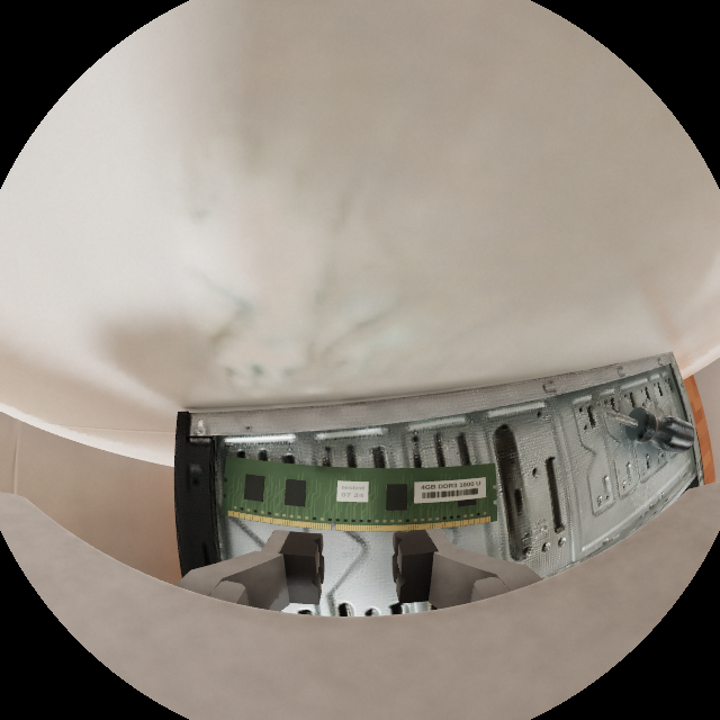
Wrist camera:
the green ram module at (x=305, y=487) z distance from camera - 4 inches
distance from camera to the black screwdriver at (x=645, y=419) - 4 inches
d(the spot at (x=617, y=456), the green ram module at (x=305, y=487)) - 8 inches
the spot at (x=519, y=455) camera distance - 5 inches
est. distance the black screwdriver at (x=645, y=419) to the spot at (x=233, y=450) - 10 inches
camera depth of the spot at (x=226, y=537) - 4 inches
camera depth of the spot at (x=270, y=477) - 5 inches
